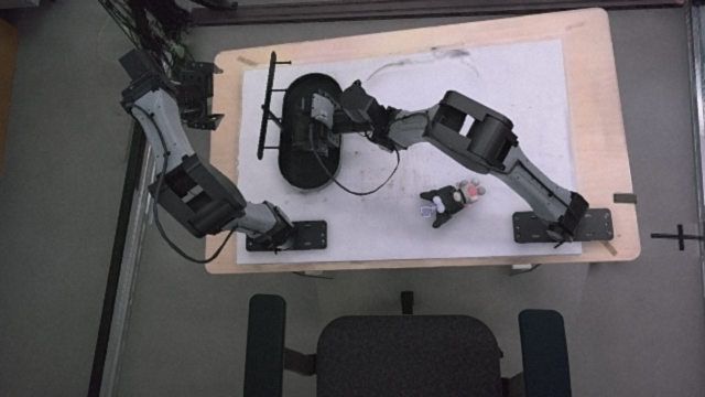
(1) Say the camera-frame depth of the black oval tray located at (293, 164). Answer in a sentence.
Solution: Its depth is about 45.6 inches.
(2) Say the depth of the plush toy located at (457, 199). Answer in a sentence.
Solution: Its depth is about 40.4 inches.
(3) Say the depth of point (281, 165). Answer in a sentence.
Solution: Its depth is about 45.6 inches.
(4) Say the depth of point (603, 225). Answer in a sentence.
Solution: Its depth is about 39.2 inches.
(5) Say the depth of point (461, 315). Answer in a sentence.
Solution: Its depth is about 48.3 inches.
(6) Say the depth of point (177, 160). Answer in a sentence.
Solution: Its depth is about 28.0 inches.
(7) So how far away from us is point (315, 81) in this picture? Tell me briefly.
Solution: Depth: 47.0 inches.
